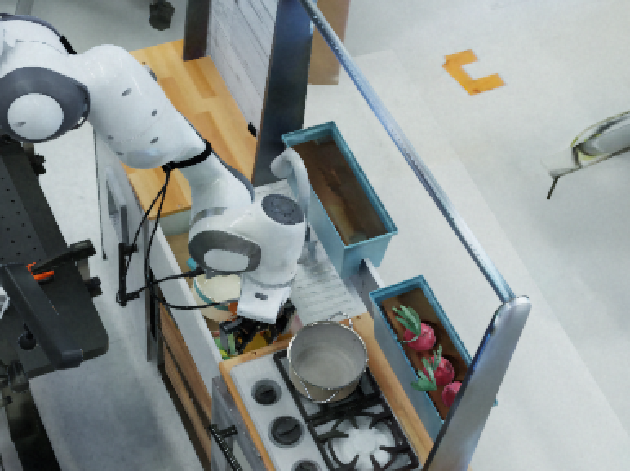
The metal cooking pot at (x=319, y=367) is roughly 13 centimeters across.
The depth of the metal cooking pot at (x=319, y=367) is 200 centimeters.
